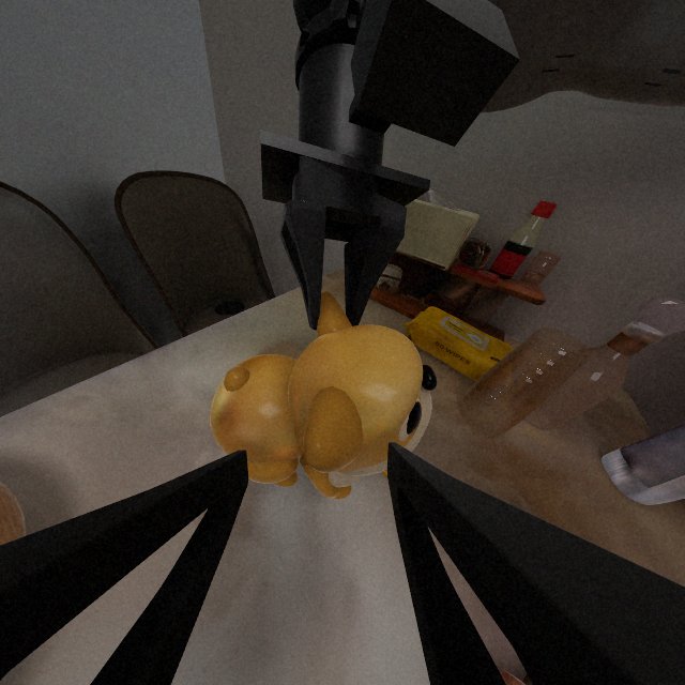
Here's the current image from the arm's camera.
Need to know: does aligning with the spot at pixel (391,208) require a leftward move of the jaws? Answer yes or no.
no

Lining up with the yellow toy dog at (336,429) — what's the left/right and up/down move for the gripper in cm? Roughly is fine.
right: 1 centimetre, then up: 1 centimetre

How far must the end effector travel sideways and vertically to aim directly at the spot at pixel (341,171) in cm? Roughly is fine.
right: 1 centimetre, then up: 13 centimetres

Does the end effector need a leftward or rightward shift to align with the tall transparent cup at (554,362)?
right

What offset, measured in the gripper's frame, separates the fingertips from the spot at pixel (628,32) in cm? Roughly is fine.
right: 18 centimetres, then up: 22 centimetres, then forward: 8 centimetres

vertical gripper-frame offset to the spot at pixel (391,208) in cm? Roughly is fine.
up: 12 centimetres

